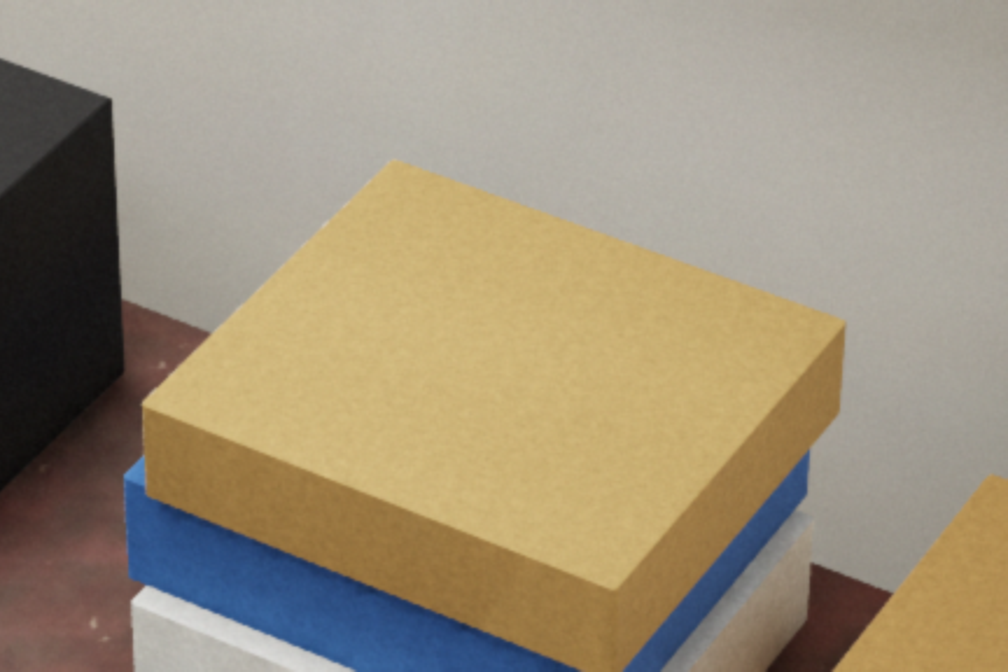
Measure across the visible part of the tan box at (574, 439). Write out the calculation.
Real size ~ 19.9 cm
Opposite edges: (240, 305), (755, 512)
Apparent size = sqrt((755 - 240)**2 + (512 - 305)**2) = 555 px
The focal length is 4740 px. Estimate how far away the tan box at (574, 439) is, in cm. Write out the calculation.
Distance from the camera = focal length * real size / apparent size = 4740 * 19.9 / 555 = 170.0 cm
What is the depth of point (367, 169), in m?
2.06
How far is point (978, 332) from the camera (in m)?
2.00
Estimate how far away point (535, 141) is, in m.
2.02
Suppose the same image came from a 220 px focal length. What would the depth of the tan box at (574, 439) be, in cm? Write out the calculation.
Distance from the camera = focal length * real size / apparent size = 220 * 19.9 / 555 = 7.9 cm
